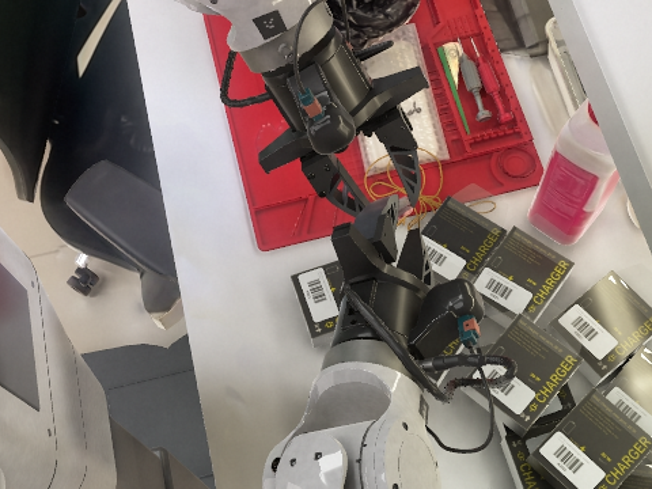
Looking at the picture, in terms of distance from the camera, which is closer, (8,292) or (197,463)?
(8,292)

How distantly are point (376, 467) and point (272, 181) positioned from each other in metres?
0.55

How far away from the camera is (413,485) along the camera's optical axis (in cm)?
57.8

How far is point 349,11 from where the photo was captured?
1.03 meters

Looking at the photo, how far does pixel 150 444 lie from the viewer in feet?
5.73

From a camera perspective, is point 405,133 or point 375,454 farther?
point 405,133

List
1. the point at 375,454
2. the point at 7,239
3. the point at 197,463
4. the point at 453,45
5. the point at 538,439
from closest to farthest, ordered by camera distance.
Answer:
the point at 375,454, the point at 7,239, the point at 538,439, the point at 453,45, the point at 197,463

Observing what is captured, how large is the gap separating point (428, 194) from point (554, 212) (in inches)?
5.76

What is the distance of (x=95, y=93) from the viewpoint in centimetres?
154.8

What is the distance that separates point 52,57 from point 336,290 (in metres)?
0.77

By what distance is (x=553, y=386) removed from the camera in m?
0.89

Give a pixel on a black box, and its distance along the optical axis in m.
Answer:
(606, 451), 0.861 m

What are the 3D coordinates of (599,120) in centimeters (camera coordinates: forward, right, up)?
(55.4, 16.1, 7.3)

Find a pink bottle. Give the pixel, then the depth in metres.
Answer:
[569, 198], 0.923 metres

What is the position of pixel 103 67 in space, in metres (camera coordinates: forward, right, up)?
(1.568, -0.377, 0.301)

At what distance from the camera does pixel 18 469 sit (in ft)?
1.82

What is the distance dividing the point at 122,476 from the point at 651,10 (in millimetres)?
670

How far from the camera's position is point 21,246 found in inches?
78.22

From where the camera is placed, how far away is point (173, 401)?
1.78 meters
